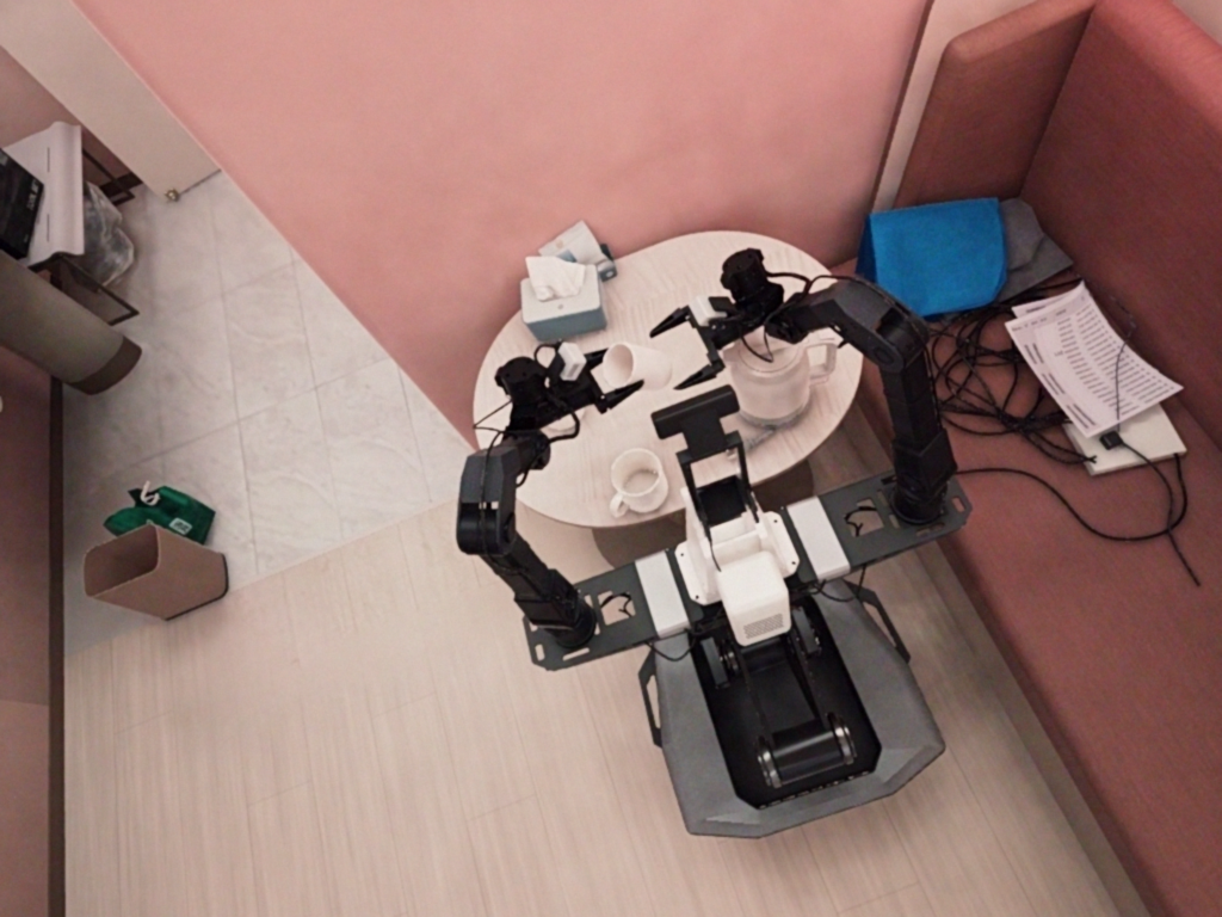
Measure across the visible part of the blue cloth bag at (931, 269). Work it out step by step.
Actual size ≈ 27.0 cm
Edge pixels: (924, 205), (938, 322)
Size in pixels = √((938 - 924)² + (322 - 205)²) = 118 px
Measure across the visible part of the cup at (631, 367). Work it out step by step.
Actual size ≈ 11.7 cm
Edge pixels: (602, 362), (671, 376)
Size in pixels = √((671 - 602)² + (376 - 362)²) = 70 px
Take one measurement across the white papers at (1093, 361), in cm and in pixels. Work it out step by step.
Actual size ≈ 29.0 cm
Edge pixels: (1048, 305), (1135, 414)
Size in pixels = √((1135 - 1048)² + (414 - 305)²) = 139 px
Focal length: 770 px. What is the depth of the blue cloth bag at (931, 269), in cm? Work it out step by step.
Distance = focal length · actual size / size in pixels = 770 · 27.0 / 118 = 176.2 cm
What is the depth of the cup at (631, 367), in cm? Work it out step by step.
Distance = focal length · actual size / size in pixels = 770 · 11.7 / 70 = 128.7 cm
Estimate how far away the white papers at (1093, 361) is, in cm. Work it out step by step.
Distance = focal length · actual size / size in pixels = 770 · 29.0 / 139 = 160.6 cm
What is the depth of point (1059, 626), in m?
1.497
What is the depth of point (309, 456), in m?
2.588
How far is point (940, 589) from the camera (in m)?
1.956
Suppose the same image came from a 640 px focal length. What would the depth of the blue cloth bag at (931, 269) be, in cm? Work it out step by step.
Distance = focal length · actual size / size in pixels = 640 · 27.0 / 118 = 146.4 cm
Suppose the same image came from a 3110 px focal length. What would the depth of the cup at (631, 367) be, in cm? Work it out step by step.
Distance = focal length · actual size / size in pixels = 3110 · 11.7 / 70 = 519.8 cm
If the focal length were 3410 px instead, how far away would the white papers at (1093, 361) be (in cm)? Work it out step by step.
Distance = focal length · actual size / size in pixels = 3410 · 29.0 / 139 = 711.4 cm
